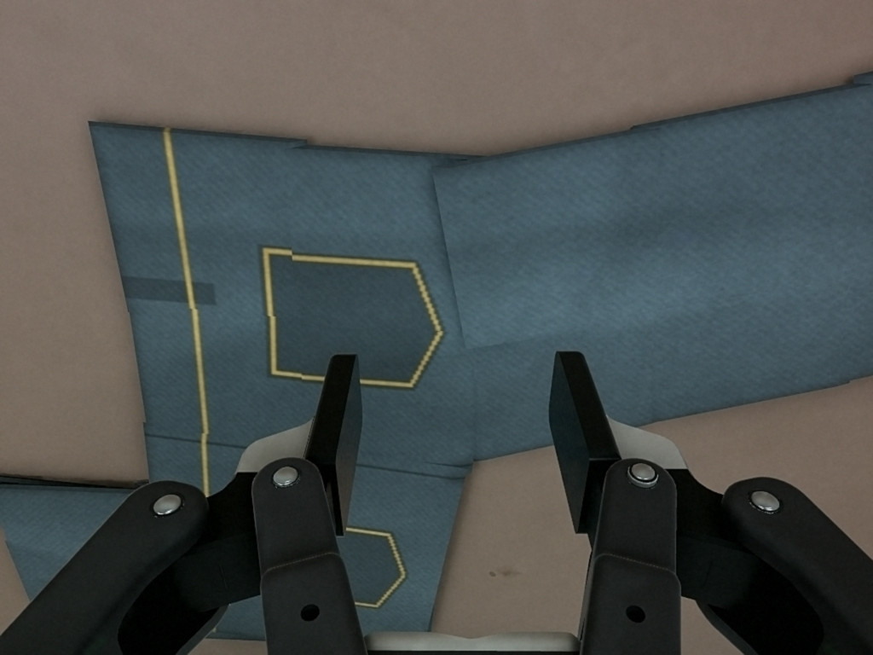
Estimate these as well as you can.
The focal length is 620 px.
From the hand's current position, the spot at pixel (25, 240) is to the left.
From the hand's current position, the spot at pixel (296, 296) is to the left.
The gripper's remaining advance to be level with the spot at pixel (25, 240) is 12 centimeters.
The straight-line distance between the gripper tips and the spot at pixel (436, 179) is 10 centimeters.
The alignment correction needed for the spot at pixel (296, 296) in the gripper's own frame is 6 centimeters left and 3 centimeters down.
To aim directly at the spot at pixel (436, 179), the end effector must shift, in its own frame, up.
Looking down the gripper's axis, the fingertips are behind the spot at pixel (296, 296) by 11 centimeters.
